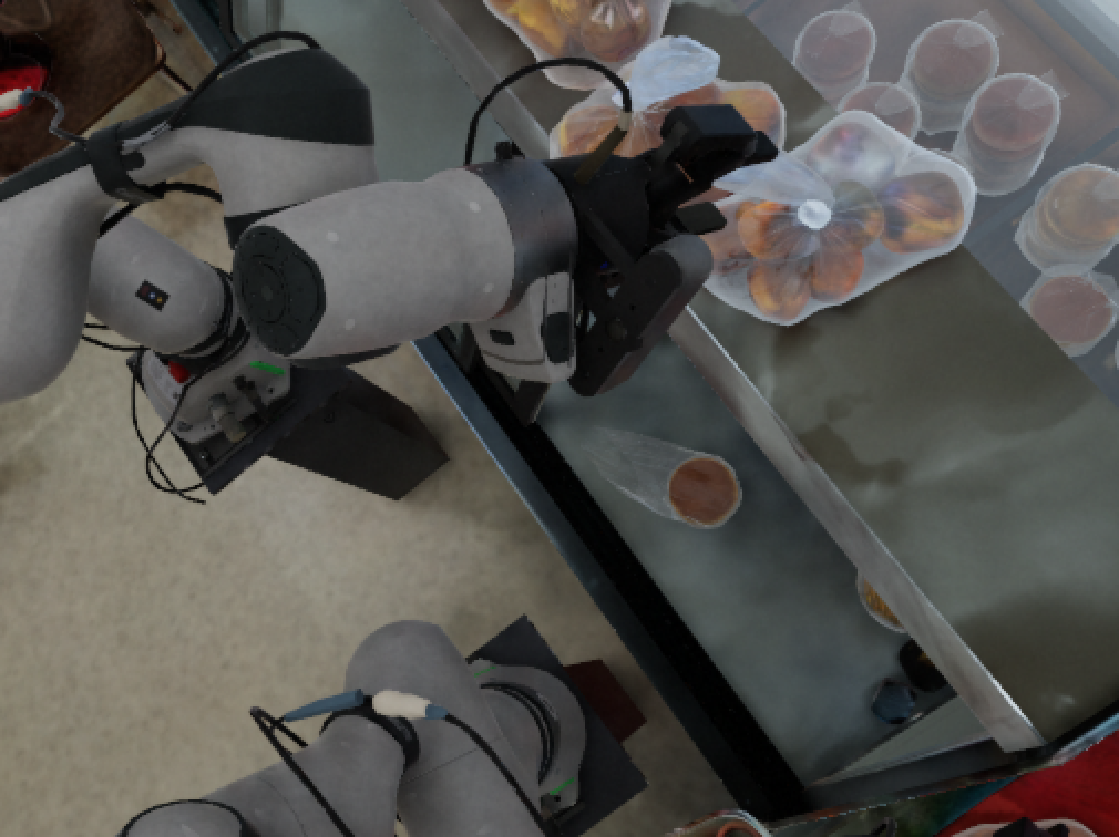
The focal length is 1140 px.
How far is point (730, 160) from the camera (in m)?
0.70
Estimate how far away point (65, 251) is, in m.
0.72
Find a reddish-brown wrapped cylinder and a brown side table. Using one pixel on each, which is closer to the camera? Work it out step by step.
Reddish-brown wrapped cylinder: pixel (701, 479), depth ≈ 128.3 cm
Brown side table: pixel (74, 5), depth ≈ 214.6 cm
Compare the depths: 128.3 < 214.6
Answer: reddish-brown wrapped cylinder
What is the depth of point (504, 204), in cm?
61.4
